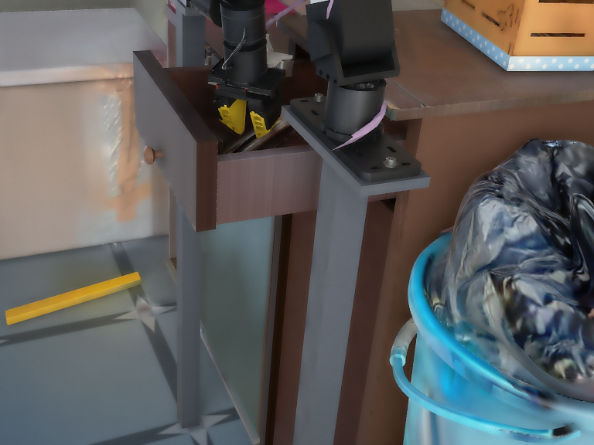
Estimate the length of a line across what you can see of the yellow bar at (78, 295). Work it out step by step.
Actual span ≈ 39.5 cm
Endpoints: (6, 318), (139, 277)
Span in pixels = √((139 − 6)² + (318 − 277)²) = 139 px
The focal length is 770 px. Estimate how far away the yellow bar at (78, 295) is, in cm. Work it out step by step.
Distance = focal length × actual span / span in pixels = 770 × 39.5 / 139 = 218.8 cm
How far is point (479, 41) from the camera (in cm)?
116.5
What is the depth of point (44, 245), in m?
2.40
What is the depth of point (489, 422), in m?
0.81
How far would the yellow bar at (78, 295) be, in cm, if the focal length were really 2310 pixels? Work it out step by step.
Distance = focal length × actual span / span in pixels = 2310 × 39.5 / 139 = 656.4 cm
